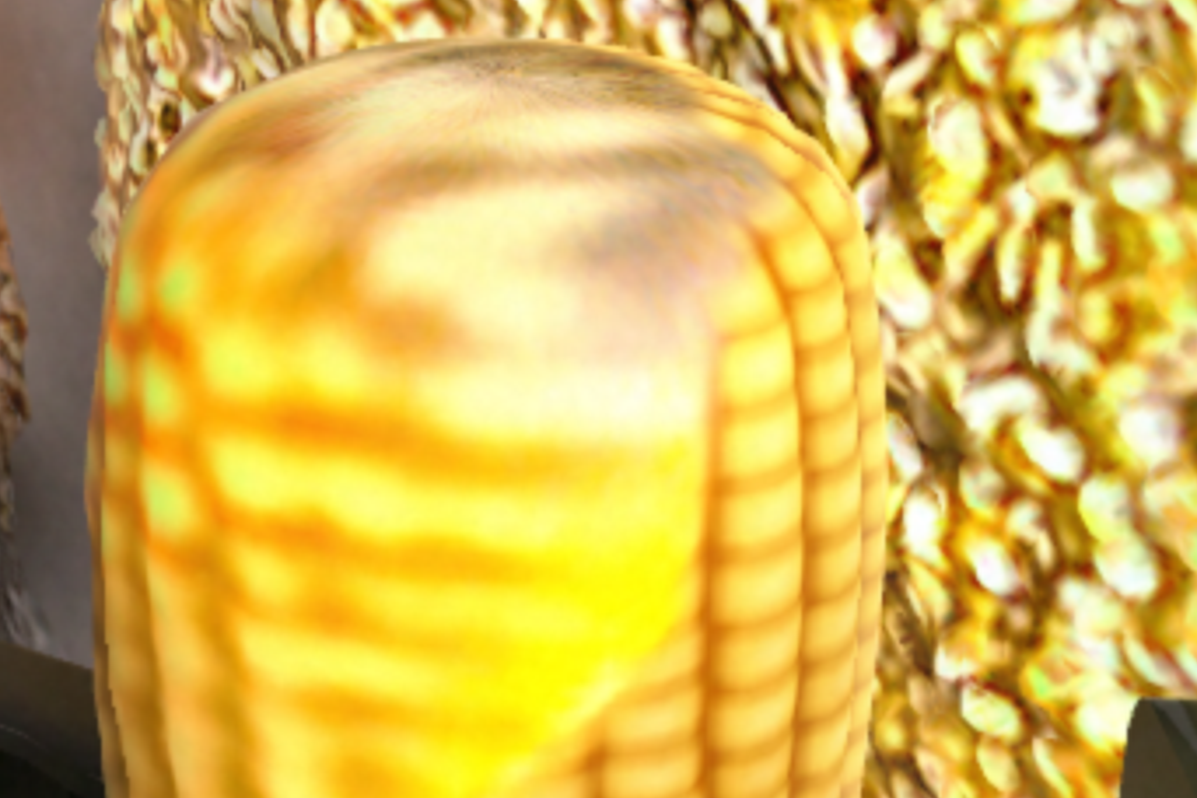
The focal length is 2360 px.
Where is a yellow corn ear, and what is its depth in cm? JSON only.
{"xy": [425, 344], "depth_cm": 13.9}
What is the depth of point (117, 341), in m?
0.153
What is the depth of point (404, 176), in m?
0.145
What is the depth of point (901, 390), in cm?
33.8
